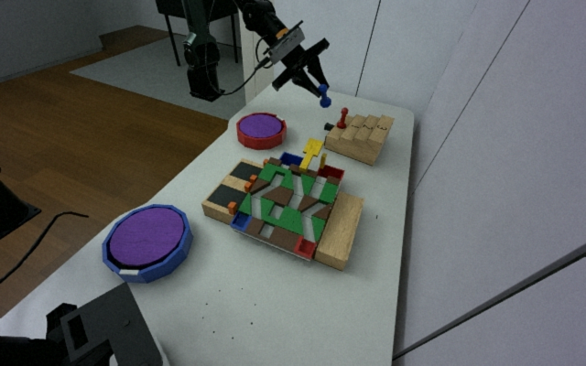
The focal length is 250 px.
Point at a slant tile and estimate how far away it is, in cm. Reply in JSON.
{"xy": [314, 223], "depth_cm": 49.0}
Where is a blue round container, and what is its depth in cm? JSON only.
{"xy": [177, 256], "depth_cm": 45.5}
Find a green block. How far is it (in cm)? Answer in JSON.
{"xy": [272, 173], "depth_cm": 56.0}
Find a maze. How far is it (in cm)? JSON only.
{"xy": [330, 250], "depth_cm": 46.9}
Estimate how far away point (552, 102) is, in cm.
25.6
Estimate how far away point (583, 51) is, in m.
0.236
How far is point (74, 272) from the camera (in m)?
0.453
